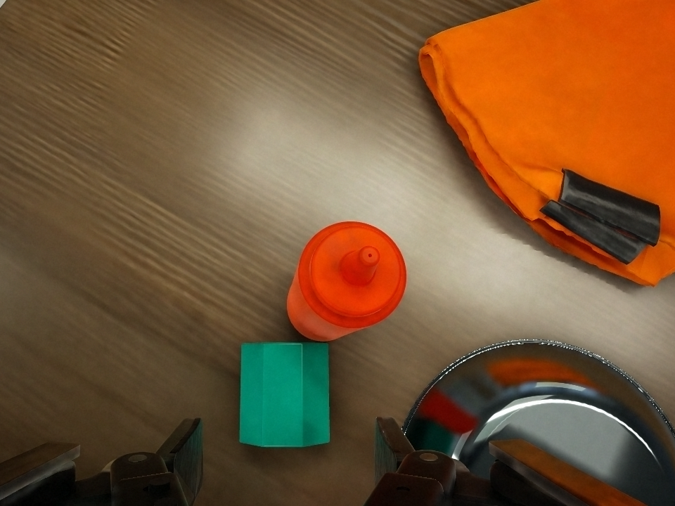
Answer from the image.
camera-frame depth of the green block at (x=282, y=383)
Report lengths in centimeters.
~19.8 centimeters
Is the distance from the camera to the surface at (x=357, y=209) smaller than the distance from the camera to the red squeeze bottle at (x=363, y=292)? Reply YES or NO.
NO
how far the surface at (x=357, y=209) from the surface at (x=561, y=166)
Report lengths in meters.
~0.096 meters
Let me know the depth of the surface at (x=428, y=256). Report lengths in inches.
~9.9 inches
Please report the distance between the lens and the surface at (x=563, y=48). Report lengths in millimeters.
~259 millimeters
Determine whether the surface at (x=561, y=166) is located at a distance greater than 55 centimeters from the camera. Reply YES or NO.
NO
